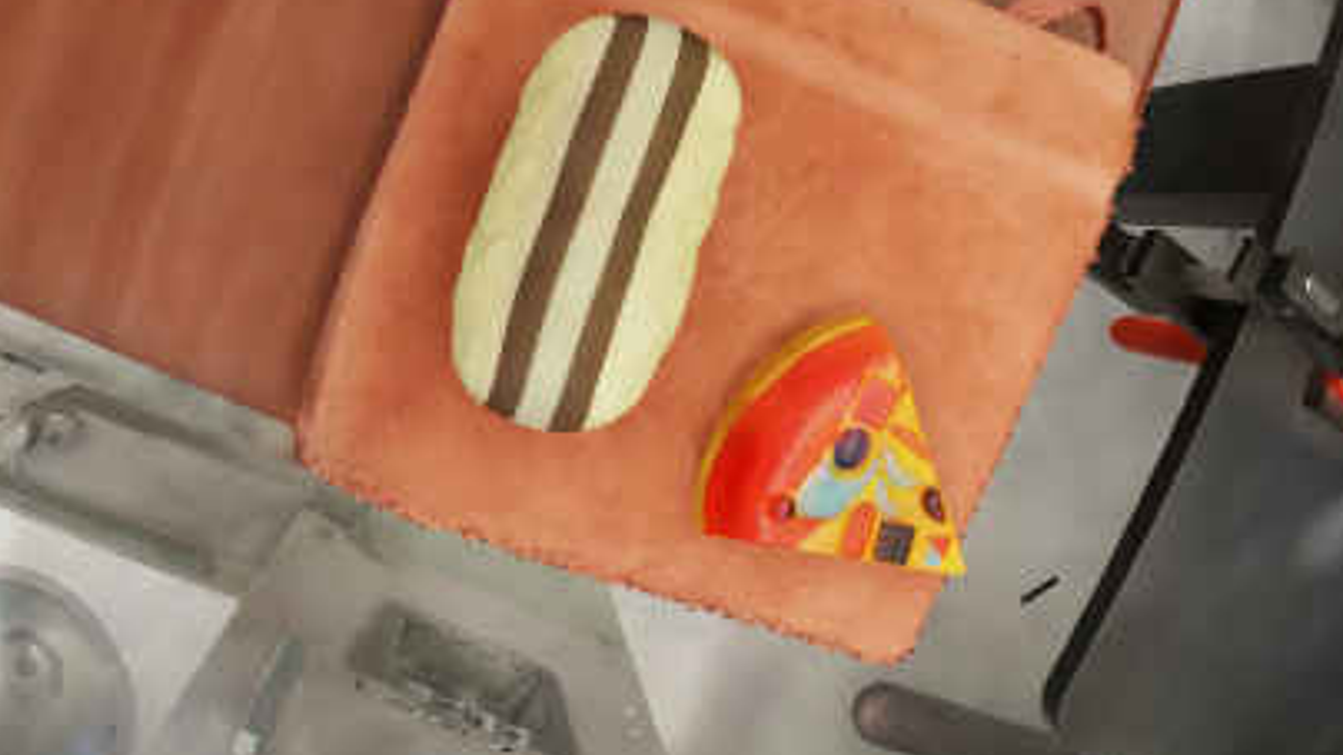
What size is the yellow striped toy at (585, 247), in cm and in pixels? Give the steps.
Real span ≈ 8.4 cm
Endpoints: (526, 425), (661, 20)
Apparent span = √((661 - 526)² + (425 - 20)²) = 427 px
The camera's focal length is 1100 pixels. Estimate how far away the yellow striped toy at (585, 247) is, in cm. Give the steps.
Depth = focal length × real span / apparent span = 1100 × 8.4 / 427 = 21.6 cm
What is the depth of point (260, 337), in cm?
27.5
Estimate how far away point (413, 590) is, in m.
0.681
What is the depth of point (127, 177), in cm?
26.3
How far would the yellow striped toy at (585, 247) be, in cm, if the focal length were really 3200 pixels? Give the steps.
Depth = focal length × real span / apparent span = 3200 × 8.4 / 427 = 63.0 cm
